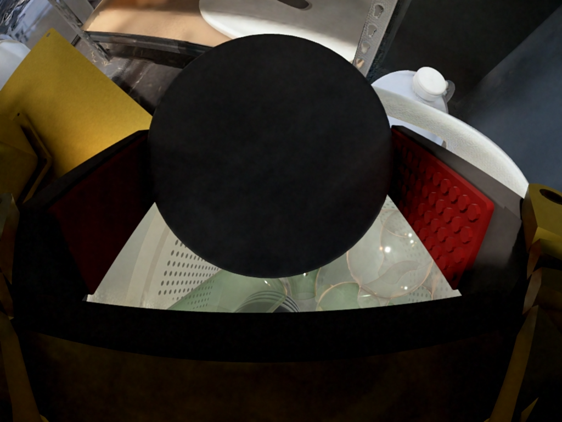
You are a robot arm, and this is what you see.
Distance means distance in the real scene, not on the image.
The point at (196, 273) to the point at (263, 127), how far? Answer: Roughly 0.237 metres
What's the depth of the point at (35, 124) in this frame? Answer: Roughly 0.382 metres
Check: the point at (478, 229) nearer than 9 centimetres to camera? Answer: Yes
